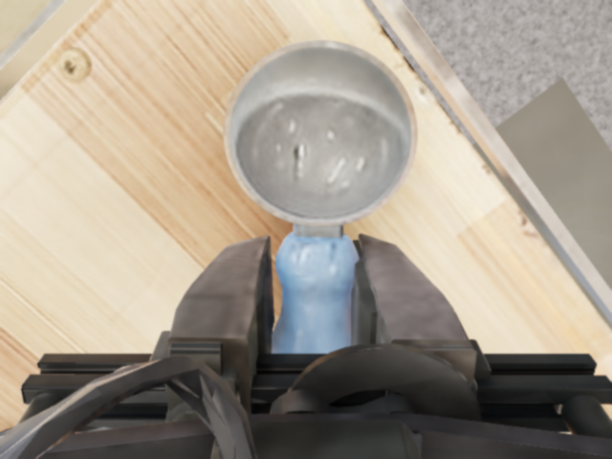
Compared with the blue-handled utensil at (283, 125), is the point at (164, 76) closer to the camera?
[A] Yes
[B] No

[B] No

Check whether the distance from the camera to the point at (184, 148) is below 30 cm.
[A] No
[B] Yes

[B] Yes

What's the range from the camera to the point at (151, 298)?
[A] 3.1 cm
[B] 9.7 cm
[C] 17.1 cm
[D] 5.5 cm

[C] 17.1 cm

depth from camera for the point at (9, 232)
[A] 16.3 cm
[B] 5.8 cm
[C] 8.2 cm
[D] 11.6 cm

[A] 16.3 cm

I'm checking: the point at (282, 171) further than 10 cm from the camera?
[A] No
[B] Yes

[B] Yes

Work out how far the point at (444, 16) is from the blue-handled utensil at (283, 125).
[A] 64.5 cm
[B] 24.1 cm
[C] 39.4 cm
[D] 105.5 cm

[A] 64.5 cm

